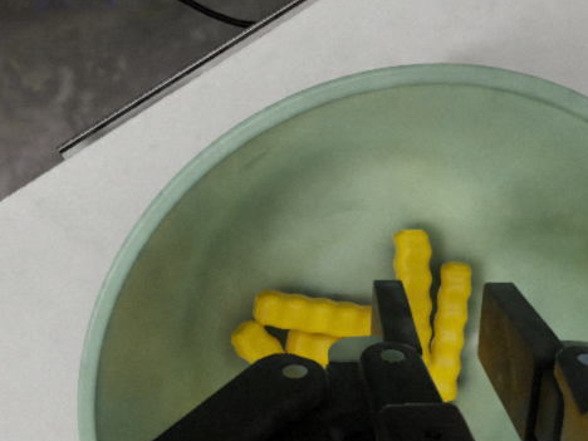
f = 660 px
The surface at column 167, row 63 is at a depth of 107.0cm.
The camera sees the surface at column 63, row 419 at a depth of 24.4cm.
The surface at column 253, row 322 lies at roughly 22.3cm from the camera.
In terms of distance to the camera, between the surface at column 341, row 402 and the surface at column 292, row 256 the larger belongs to the surface at column 292, row 256.
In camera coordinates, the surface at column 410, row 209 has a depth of 23.0cm.
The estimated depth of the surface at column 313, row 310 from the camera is 22.5cm.
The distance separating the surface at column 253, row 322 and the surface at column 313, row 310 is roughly 2.1cm.
